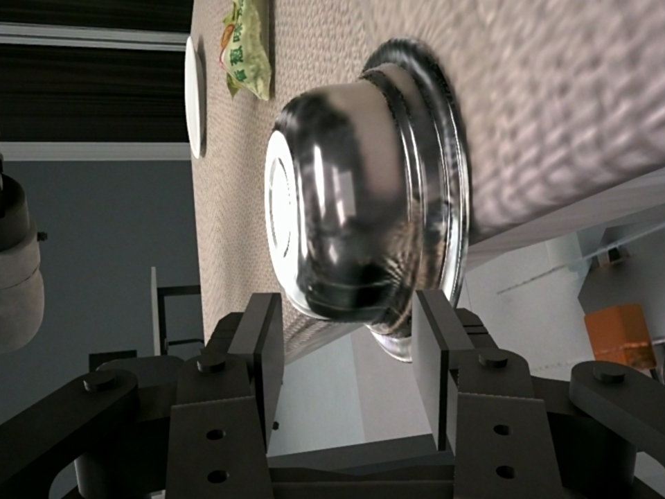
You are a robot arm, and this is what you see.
Input: How far does the camera sit from the white plate at (192, 96)?
Options: 511 millimetres | 130 millimetres | 257 millimetres | 1014 millimetres
Output: 1014 millimetres
Input: How far does the camera sit from pixel (556, 150)?
Options: 159 millimetres | 312 millimetres
Output: 159 millimetres
Input: How far does the camera sit from the orange block at (606, 337)?
Options: 288 millimetres | 2026 millimetres | 552 millimetres | 1058 millimetres
Output: 1058 millimetres
Input: How far does the camera sit from pixel (11, 482)?
Options: 8 millimetres | 83 millimetres | 18 millimetres | 39 millimetres
Output: 83 millimetres
Input: How far does the camera sit from pixel (367, 41)?
Options: 434 millimetres | 282 millimetres
Output: 282 millimetres
Input: How far does the camera sit from pixel (162, 423)?
Options: 295 millimetres | 105 millimetres | 176 millimetres
Output: 105 millimetres
Input: between pixel (225, 469) and pixel (638, 490) which is further from camera
Options: pixel (225, 469) | pixel (638, 490)
Output: pixel (638, 490)
